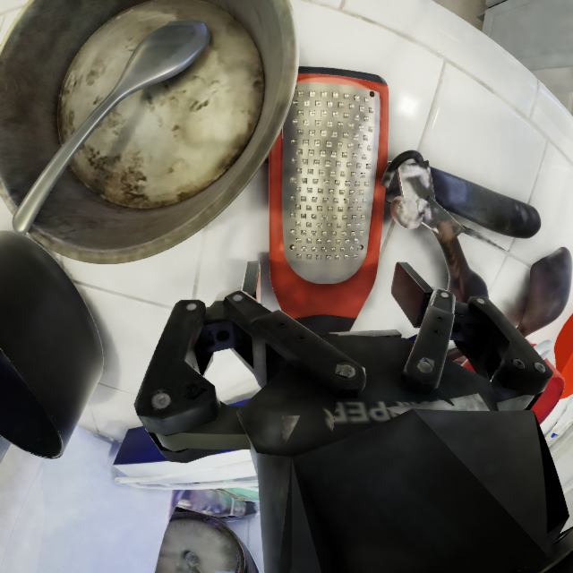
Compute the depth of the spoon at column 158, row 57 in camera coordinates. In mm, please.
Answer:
roughly 102 mm
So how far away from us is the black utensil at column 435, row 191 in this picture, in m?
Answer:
roughly 0.150 m
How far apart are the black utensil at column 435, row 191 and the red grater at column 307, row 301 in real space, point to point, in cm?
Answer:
roughly 10.6 cm
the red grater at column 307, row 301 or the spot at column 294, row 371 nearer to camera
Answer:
the spot at column 294, row 371
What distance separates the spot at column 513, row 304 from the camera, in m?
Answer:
roughly 0.207 m
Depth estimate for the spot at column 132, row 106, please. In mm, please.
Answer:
roughly 127 mm
